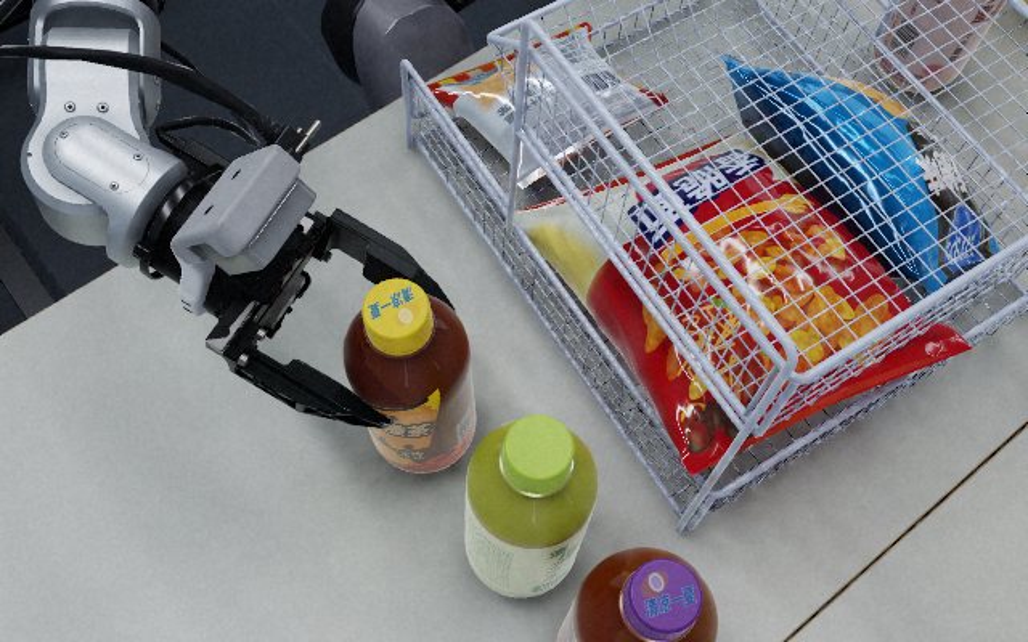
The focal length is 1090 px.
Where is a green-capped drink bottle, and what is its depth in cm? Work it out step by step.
Pixel: (505, 533)
Endpoints: (466, 498), (589, 522)
Size in the image = sqrt((589 - 466)^2 + (522 - 498)^2) = 125 px
Real size ≈ 5.5 cm
Depth = focal length * real size / size in the image = 1090 * 5.5 / 125 = 48.0 cm
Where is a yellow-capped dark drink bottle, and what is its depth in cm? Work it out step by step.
Pixel: (431, 414)
Endpoints: (363, 399), (472, 372)
Size in the image = sqrt((472 - 363)^2 + (399 - 372)^2) = 112 px
Real size ≈ 5.2 cm
Depth = focal length * real size / size in the image = 1090 * 5.2 / 112 = 50.6 cm
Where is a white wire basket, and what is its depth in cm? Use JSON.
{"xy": [654, 204], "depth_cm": 43.4}
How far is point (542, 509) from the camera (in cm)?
45.9
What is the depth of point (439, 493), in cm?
60.1
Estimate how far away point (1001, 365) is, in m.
0.649
